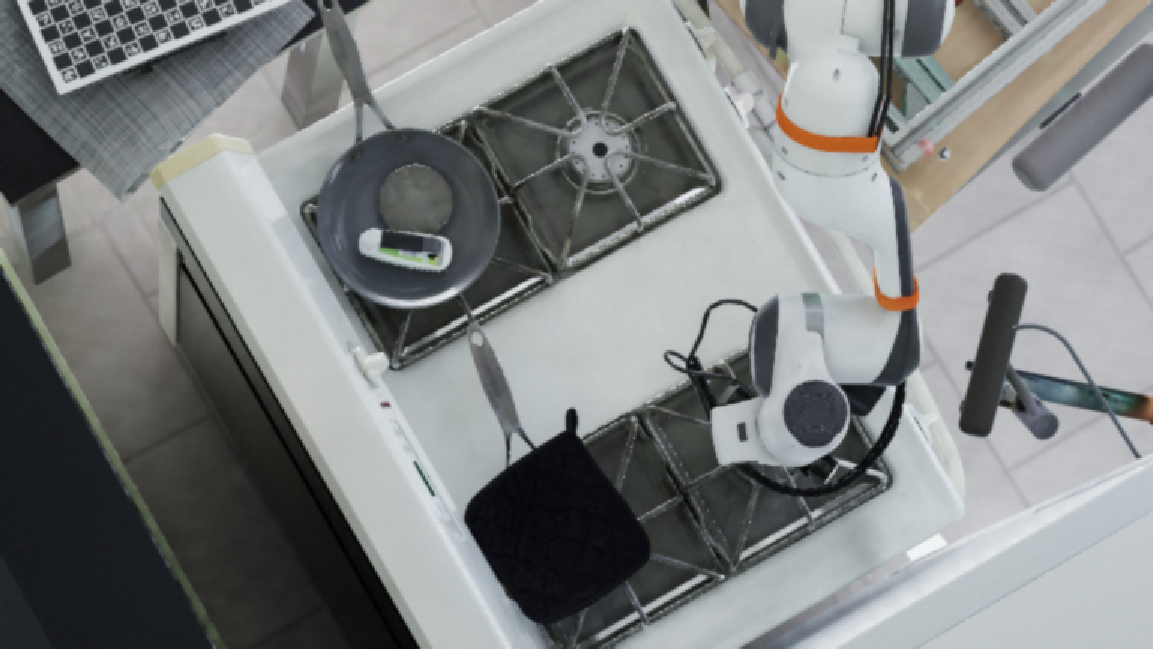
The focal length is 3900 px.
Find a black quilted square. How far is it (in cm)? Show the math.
Position in the image: (565, 496)
Opposite edges: (517, 461), (597, 600)
Span in the image = sqrt((597 - 517)^2 + (600 - 461)^2) = 160 px
Physical span ≈ 17.6 cm
Depth = focal length * physical span / span in the image = 3900 * 17.6 / 160 = 429.0 cm
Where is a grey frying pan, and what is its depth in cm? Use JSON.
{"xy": [478, 212], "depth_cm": 442.0}
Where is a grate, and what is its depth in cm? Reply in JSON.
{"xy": [754, 495], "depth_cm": 441.7}
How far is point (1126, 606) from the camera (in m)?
3.67
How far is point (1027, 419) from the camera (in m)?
4.07
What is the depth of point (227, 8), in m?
4.58
